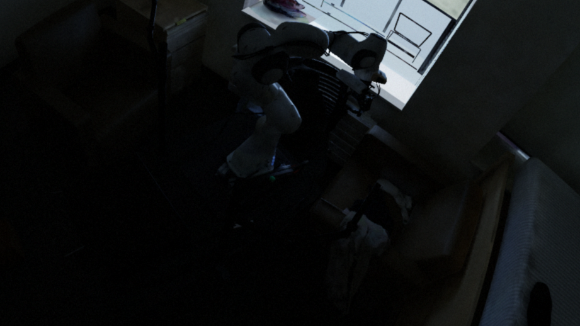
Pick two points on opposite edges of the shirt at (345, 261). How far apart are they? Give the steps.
Physical size: about 21.0 cm
Endpoints: (328, 251), (365, 273)
Size in pixels = sqrt((365 - 328)^2 + (273 - 251)^2) = 43 px
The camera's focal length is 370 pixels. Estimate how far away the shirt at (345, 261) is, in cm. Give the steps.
Distance = focal length * physical size / size in pixels = 370 * 21.0 / 43 = 180.7 cm
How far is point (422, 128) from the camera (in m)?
2.212
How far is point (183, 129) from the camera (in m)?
2.598
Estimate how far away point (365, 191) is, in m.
2.163
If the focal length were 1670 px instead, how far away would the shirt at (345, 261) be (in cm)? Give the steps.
Distance = focal length * physical size / size in pixels = 1670 * 21.0 / 43 = 815.6 cm
